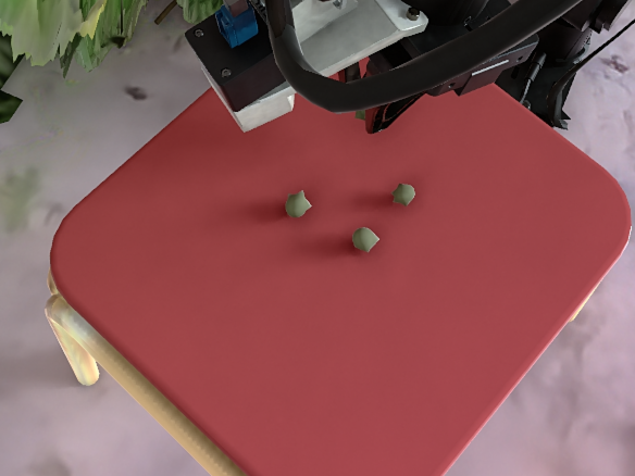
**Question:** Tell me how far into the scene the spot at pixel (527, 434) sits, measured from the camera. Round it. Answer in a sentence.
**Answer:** Seen from the camera, the spot at pixel (527, 434) lies at a depth of 64 cm.

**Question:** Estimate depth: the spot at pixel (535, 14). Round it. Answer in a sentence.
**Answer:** The spot at pixel (535, 14) appears at a camera distance of 18 cm.

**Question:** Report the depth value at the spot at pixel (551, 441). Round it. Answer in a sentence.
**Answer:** The depth of the spot at pixel (551, 441) is 64 cm.

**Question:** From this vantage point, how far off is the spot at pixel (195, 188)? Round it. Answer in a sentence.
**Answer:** The spot at pixel (195, 188) appears at a camera distance of 44 cm.

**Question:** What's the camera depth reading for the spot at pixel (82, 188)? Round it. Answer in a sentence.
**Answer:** The depth at the spot at pixel (82, 188) is 72 cm.

